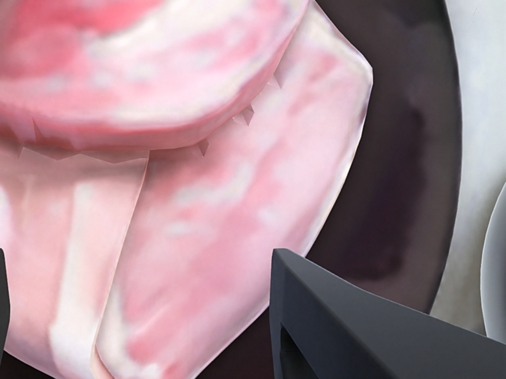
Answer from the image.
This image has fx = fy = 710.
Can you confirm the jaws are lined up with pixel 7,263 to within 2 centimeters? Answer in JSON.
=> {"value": false}
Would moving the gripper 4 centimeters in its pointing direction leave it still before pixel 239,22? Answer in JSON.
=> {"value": true}
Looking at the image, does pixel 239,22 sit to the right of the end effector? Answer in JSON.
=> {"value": true}
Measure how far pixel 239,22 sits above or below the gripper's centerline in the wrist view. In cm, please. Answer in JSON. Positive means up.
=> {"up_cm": 3.3}
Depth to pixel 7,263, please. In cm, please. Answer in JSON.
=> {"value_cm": 17.5}
